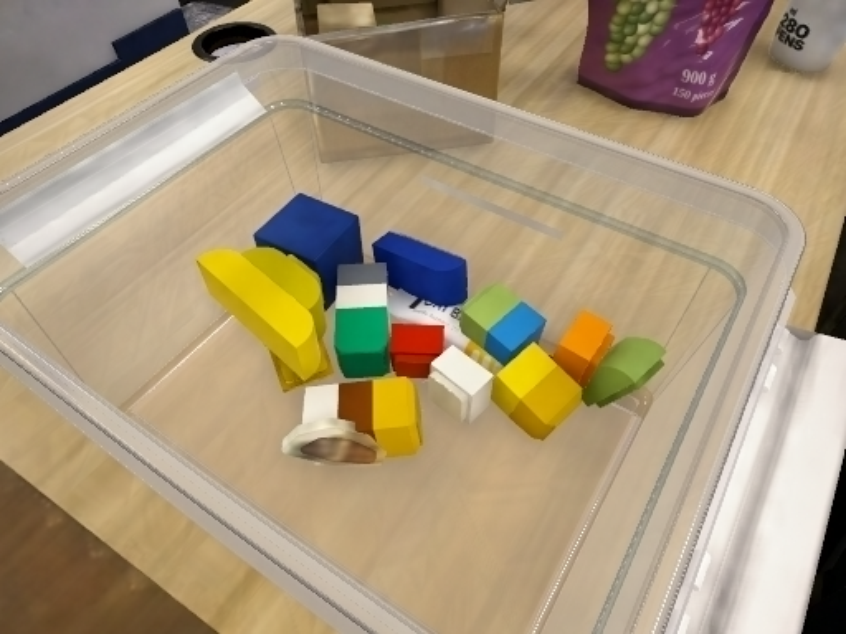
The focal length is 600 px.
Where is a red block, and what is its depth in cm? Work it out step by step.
Location: (410, 339)
Edges: (417, 323), (417, 378)
Size in the image = 378 - 323 = 55 px
True size ≈ 3.5 cm
Depth = focal length × true size / size in the image = 600 × 3.5 / 55 = 38.2 cm
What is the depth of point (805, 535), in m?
0.197
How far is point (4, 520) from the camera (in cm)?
46.1
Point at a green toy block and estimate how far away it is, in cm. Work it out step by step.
Location: (620, 365)
Edges: (588, 405), (652, 341)
Size in the image = √((652 - 588)² + (405 - 341)²) = 91 px
True size ≈ 5.4 cm
Depth = focal length × true size / size in the image = 600 × 5.4 / 91 = 35.6 cm
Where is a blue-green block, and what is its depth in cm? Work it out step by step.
Location: (501, 319)
Edges: (482, 348), (520, 300)
Size in the image = √((520 - 482)² + (348 - 300)²) = 61 px
True size ≈ 3.7 cm
Depth = focal length × true size / size in the image = 600 × 3.7 / 61 = 36.4 cm
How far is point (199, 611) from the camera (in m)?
0.295
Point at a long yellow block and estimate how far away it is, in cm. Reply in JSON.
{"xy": [294, 311], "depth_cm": 33.0}
